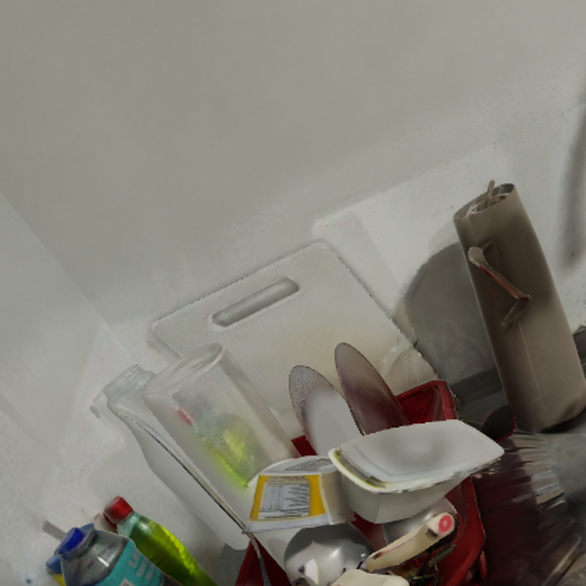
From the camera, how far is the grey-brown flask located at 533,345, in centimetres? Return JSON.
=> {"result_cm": 64.7}
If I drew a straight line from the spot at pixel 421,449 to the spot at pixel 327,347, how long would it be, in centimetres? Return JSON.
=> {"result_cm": 34.7}
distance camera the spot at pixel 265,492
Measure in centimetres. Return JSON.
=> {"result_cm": 56.0}
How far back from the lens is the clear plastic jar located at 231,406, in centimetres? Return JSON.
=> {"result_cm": 59.4}
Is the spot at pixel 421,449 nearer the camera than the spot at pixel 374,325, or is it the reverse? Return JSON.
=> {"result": "spot at pixel 421,449"}
